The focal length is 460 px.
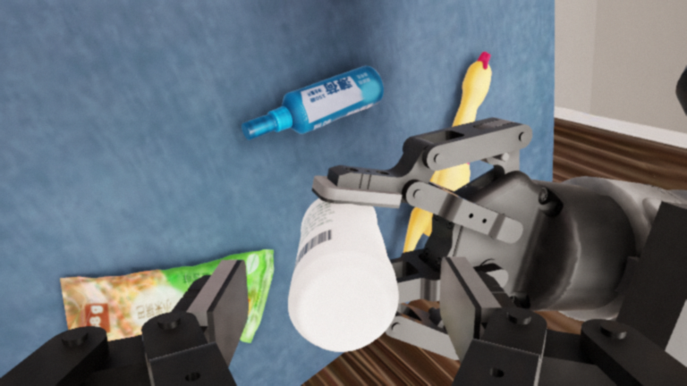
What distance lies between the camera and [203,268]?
0.475 metres

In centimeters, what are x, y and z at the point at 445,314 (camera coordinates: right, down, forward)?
(3.2, 3.9, 14.5)

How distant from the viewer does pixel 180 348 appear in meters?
0.095

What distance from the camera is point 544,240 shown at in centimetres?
24.3

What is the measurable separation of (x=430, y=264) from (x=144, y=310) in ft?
1.035

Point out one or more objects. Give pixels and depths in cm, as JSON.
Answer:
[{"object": "blue spray bottle", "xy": [361, 94], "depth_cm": 48.6}, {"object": "yellow rubber chicken", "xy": [473, 81], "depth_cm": 60.5}, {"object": "white bottle", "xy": [353, 306], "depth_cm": 14.3}]

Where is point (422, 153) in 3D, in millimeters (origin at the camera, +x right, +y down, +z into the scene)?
(37, -19, 212)

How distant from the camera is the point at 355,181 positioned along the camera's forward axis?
0.204 m

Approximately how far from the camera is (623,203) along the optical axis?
25.5 cm

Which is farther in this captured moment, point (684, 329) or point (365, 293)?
point (684, 329)

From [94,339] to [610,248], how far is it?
0.236 metres

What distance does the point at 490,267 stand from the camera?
0.776 feet

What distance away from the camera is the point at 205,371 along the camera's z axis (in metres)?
0.080

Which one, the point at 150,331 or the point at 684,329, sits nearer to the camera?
the point at 150,331

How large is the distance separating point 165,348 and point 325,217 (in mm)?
97

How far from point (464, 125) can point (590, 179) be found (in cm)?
10.0

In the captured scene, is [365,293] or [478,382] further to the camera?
[365,293]

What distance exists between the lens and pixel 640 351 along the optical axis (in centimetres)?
9.2
